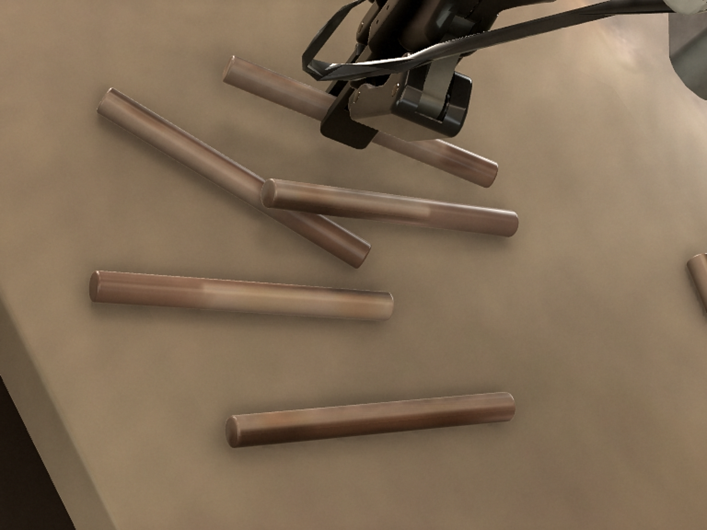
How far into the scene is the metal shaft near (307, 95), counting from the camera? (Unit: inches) 25.9 inches
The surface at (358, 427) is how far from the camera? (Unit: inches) 23.9 inches
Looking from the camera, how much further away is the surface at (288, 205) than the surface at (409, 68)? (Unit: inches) 3.5 inches
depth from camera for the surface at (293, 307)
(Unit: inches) 24.6 inches
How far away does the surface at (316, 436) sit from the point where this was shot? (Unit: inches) 23.6 inches
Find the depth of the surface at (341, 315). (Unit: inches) 25.0 inches
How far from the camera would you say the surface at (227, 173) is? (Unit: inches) 25.4 inches
